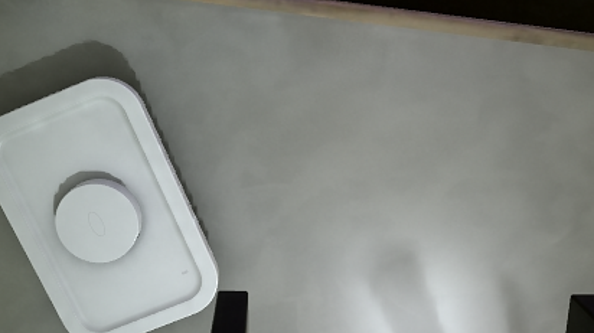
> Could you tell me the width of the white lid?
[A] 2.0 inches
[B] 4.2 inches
B
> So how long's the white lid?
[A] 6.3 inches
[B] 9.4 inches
A
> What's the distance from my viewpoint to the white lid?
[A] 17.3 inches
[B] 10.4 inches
A
